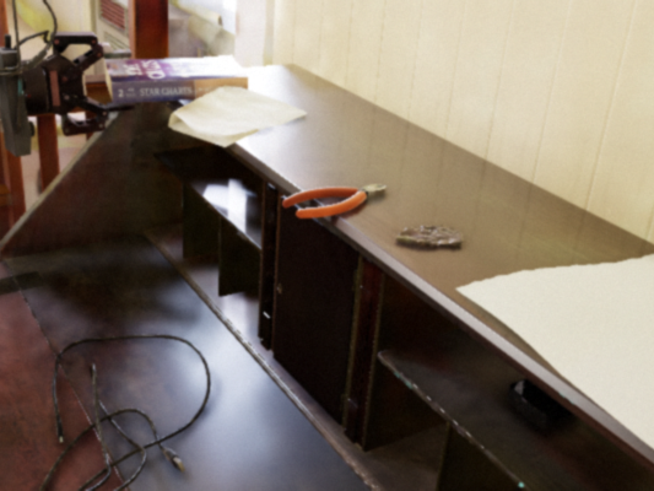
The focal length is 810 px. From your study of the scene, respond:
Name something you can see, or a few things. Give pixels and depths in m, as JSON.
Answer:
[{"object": "black cable", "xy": [173, 458], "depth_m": 0.836}, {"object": "paper", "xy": [230, 117], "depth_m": 1.070}, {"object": "thick book", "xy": [177, 75], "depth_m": 1.134}]

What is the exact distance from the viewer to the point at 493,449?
2.310 ft

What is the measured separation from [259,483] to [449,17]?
62.9cm

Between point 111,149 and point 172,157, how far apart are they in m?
0.093

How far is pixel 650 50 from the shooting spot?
820 mm

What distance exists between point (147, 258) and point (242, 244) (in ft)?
0.646

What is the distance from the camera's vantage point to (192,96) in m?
1.138

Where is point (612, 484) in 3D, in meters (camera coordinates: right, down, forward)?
(0.237, 0.198, 0.677)

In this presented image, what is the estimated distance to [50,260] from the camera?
3.995ft

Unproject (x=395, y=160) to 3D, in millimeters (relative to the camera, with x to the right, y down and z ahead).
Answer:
(83, -104, 987)

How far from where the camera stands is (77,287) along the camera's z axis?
115.4cm

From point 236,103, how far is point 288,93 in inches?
4.64

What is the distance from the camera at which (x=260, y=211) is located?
1.108 meters

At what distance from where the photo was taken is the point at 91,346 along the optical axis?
3.375 feet

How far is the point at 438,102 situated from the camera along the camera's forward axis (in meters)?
1.108

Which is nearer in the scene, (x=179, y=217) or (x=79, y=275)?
(x=79, y=275)

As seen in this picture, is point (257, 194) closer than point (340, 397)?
No

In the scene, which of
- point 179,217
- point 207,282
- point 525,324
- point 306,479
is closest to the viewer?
point 525,324
